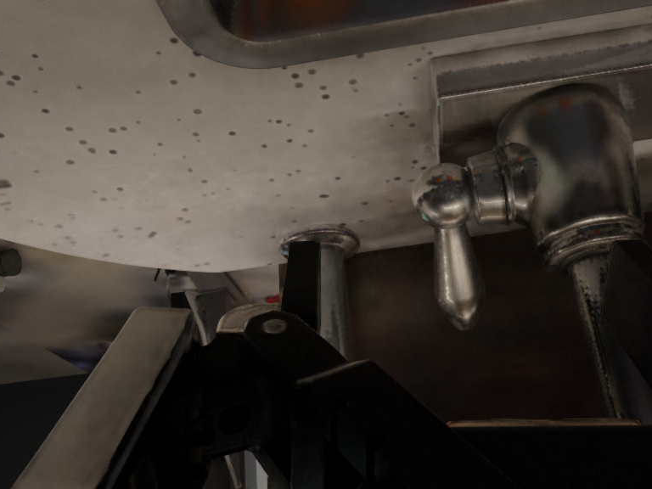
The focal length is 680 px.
What's the distance between the point at (71, 261) and the tap lever near (440, 183)? [millimetres]
1599 mm
does the tap lever near (440, 183) exceed 100 mm in distance from the camera
Answer yes or no.
yes
I want to know how far the point at (453, 283) is from the camera. [millimetres]
263 mm
